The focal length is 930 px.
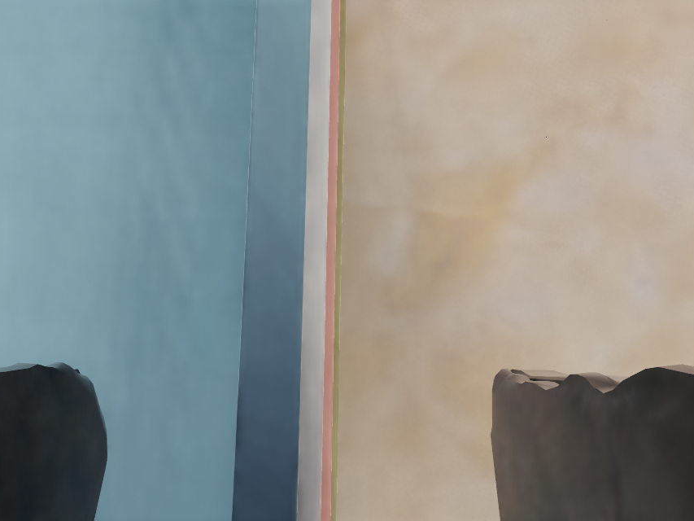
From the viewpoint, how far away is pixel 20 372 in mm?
81

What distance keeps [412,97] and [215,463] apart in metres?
0.188

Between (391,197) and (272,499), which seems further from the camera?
(391,197)

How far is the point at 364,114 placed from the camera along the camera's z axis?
0.328m

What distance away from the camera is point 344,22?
24.1cm

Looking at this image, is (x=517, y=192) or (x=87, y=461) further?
(x=517, y=192)

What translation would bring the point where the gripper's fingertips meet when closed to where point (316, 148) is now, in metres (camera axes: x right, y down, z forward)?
(0.002, -0.028, 0.046)

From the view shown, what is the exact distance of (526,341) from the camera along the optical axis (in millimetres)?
303

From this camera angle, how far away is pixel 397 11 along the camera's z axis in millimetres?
340

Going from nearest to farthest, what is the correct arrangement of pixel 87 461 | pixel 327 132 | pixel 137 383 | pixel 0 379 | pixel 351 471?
pixel 0 379
pixel 87 461
pixel 327 132
pixel 137 383
pixel 351 471

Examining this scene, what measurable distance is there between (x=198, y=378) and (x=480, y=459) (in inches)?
5.44

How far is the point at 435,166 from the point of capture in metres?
0.322

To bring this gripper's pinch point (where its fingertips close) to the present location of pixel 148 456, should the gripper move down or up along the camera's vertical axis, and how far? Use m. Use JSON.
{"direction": "down", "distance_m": 0.027}

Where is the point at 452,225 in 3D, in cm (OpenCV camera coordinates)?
(3.6, -1.2, 31.5)

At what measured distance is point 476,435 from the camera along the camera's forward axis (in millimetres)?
295

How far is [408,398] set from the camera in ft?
0.980

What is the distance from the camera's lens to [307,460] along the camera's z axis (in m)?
0.132

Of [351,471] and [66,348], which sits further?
[351,471]

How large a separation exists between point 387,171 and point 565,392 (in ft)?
0.839

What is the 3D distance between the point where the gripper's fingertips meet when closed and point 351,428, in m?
0.201

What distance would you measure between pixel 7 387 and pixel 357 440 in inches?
8.83

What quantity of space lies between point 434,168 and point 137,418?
6.73 inches

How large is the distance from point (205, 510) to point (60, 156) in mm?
79

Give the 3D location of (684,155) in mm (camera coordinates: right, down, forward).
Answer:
(117, -36, 320)

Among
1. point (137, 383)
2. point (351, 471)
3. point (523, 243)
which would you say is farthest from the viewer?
point (523, 243)

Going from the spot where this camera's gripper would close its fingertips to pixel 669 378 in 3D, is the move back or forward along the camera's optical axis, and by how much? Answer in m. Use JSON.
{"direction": "back", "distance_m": 0.053}

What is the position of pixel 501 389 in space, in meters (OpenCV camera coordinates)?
(0.016, 0.014, 0.097)
